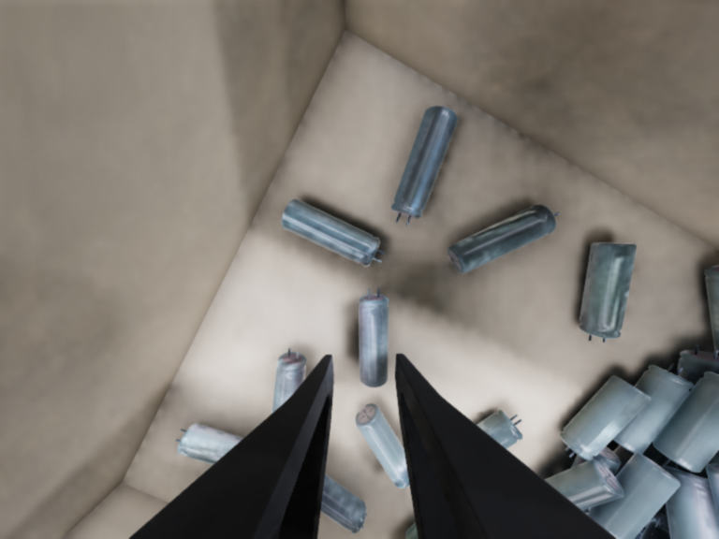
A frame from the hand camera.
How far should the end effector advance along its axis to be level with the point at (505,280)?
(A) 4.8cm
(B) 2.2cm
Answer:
B
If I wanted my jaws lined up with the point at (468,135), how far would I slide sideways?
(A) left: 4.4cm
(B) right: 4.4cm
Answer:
B
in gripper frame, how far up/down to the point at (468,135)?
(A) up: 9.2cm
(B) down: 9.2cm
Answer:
A
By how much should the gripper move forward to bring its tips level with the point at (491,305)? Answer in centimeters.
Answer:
1.9cm
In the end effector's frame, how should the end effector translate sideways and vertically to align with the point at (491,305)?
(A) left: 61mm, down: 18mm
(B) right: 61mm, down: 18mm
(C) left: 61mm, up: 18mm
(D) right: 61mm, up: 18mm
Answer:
D
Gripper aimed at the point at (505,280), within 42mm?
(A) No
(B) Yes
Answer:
A
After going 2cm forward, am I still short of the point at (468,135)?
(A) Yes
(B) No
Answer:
A
